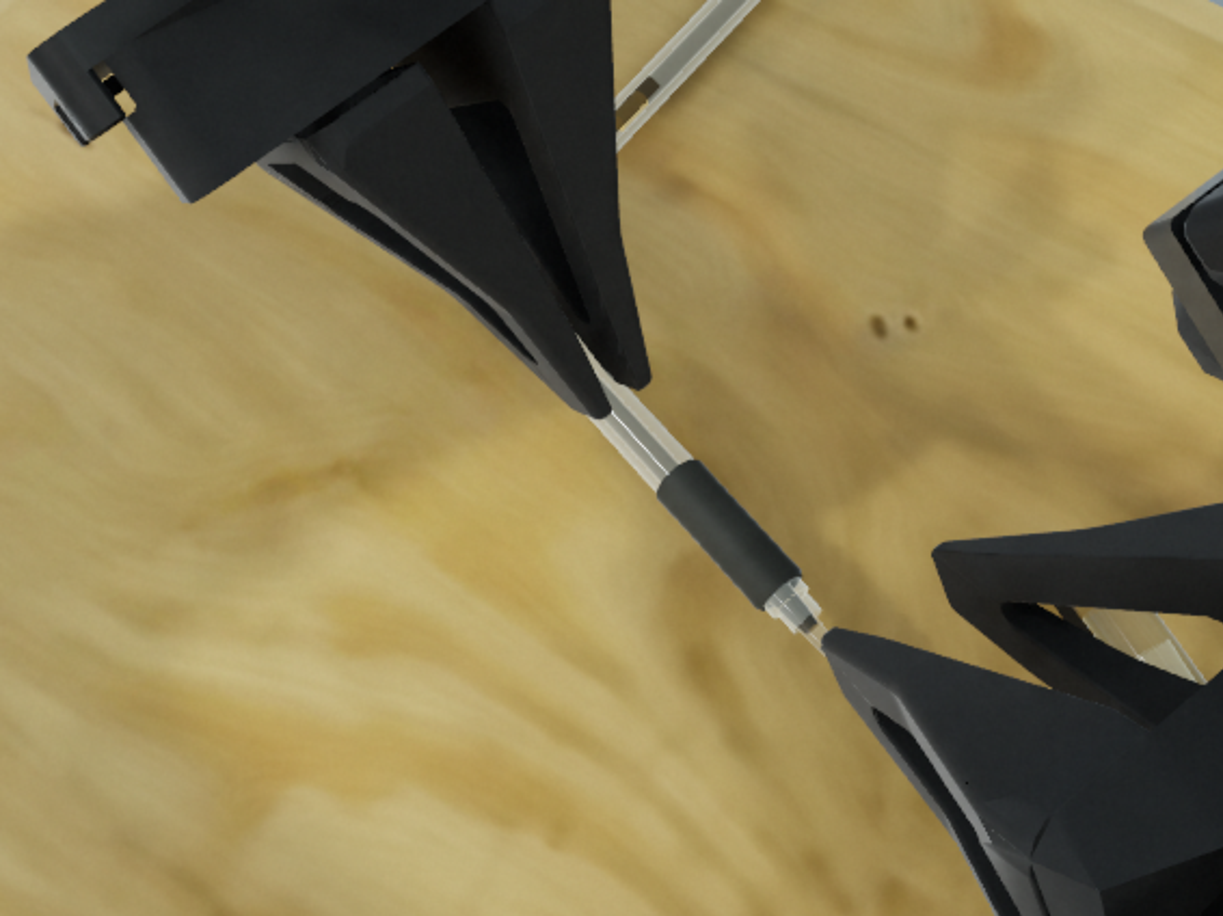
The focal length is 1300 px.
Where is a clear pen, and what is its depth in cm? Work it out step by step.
Pixel: (640, 439)
Opposite edges: (665, 508), (708, 468)
Apparent size = sqrt((708 - 665)^2 + (508 - 468)^2) = 59 px
Real size ≈ 1.1 cm
Depth = focal length * real size / apparent size = 1300 * 1.1 / 59 = 24.2 cm
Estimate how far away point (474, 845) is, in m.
0.257
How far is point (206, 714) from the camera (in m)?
0.271
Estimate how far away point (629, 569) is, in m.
0.280
